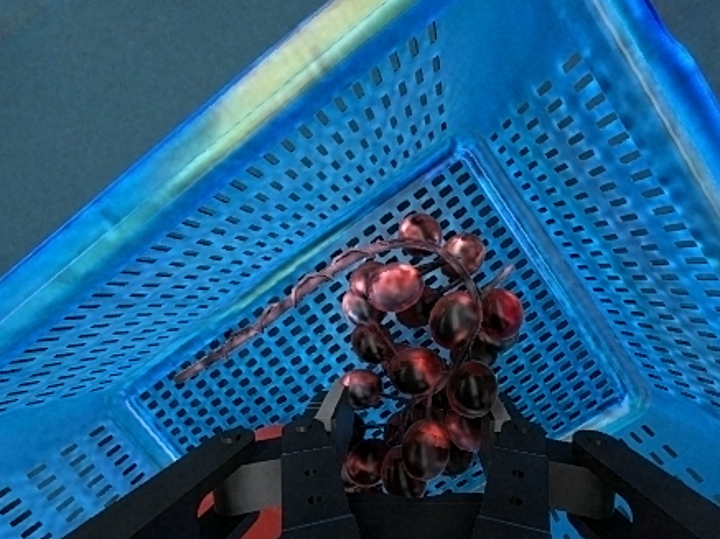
**Given 200 mm, is the blue basket at pixel (490, 43) nearer the camera than that?
A. No B. Yes**
B. Yes

**The spot at pixel (190, 45) and the spot at pixel (353, 15): which of them is farther from the lens?
A. the spot at pixel (353, 15) B. the spot at pixel (190, 45)**
B. the spot at pixel (190, 45)

**Of the spot at pixel (509, 330) and the spot at pixel (145, 267), which sits deeper in the scene?
A. the spot at pixel (145, 267) B. the spot at pixel (509, 330)**
A. the spot at pixel (145, 267)

**Estimate the camera's range to the spot at pixel (180, 33).
A. 130 mm B. 233 mm**
B. 233 mm

**What's the range from the camera to the spot at pixel (532, 304)?
A. 210 mm B. 101 mm C. 48 mm D. 437 mm**
A. 210 mm

